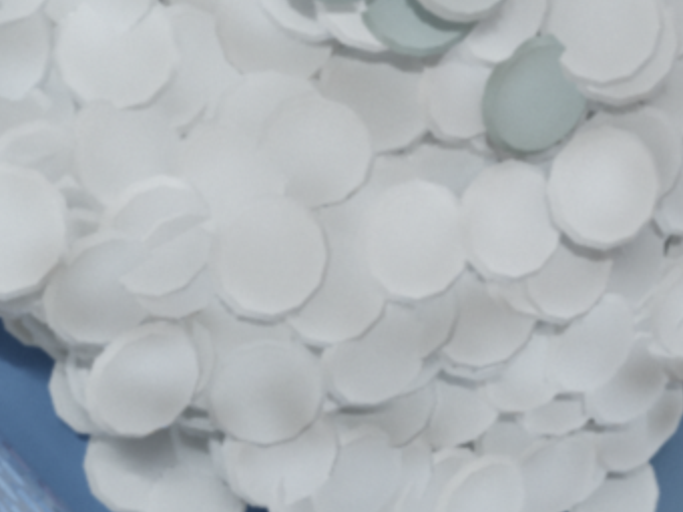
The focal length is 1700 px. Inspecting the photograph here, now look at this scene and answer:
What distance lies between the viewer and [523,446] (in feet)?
0.804

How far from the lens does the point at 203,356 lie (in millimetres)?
212

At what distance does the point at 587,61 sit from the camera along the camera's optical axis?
21.0 cm

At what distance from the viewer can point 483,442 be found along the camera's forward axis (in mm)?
242

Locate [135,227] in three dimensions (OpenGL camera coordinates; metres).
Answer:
(-0.024, 0.003, -0.200)

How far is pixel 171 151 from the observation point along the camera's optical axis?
20.4 centimetres

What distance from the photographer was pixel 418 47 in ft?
0.649

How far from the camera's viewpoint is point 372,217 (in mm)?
210

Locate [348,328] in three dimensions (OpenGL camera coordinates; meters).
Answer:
(0.001, -0.009, -0.213)

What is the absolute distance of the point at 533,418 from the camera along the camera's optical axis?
0.240m

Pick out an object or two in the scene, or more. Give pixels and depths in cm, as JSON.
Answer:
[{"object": "white disc", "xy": [248, 274], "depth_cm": 20.6}]
